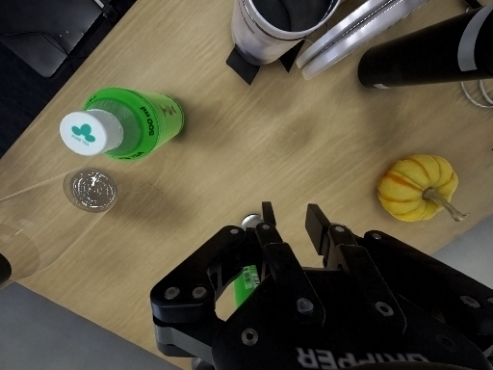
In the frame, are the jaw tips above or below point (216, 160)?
below
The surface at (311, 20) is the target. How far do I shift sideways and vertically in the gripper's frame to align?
right 3.8 centimeters, then up 17.4 centimeters
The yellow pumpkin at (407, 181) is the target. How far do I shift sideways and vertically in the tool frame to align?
right 23.9 centimeters, then down 3.6 centimeters
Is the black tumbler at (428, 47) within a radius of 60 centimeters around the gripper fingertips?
yep
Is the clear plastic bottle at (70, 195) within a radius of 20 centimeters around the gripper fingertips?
nope
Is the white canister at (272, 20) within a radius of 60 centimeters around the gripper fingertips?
yep
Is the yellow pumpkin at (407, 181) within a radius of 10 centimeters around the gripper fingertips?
nope
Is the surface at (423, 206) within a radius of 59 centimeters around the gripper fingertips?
yep
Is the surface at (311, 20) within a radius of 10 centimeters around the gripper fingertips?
nope
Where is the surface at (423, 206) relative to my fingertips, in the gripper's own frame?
right 27.5 centimeters, then down 8.2 centimeters, then forward 19.3 centimeters
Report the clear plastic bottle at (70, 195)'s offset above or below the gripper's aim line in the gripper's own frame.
down 2.2 centimeters
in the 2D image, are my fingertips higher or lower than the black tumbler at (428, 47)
lower
